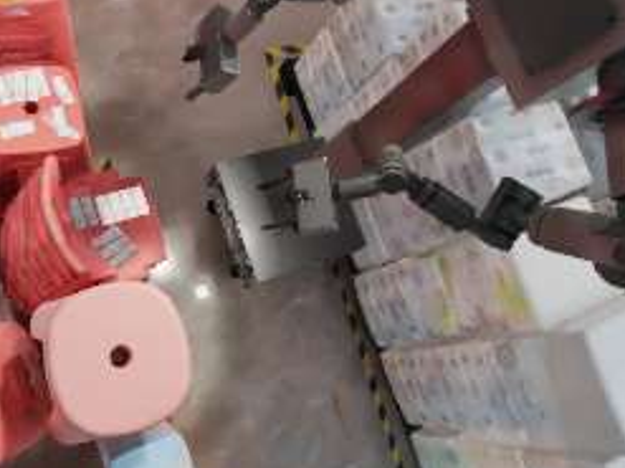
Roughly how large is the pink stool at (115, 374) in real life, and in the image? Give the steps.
Real span ≈ 25.9 cm
Opposite edges: (99, 286), (127, 434)
Apparent span = sqrt((127 - 99)^2 + (434 - 286)^2) = 151 px
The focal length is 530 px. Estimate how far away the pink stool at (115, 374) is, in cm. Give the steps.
Distance = focal length * real span / apparent span = 530 * 25.9 / 151 = 90.9 cm
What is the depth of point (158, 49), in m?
2.648
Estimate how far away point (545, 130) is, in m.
1.823
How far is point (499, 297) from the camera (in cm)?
175.3
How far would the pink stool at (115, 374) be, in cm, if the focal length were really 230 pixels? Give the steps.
Distance = focal length * real span / apparent span = 230 * 25.9 / 151 = 39.5 cm
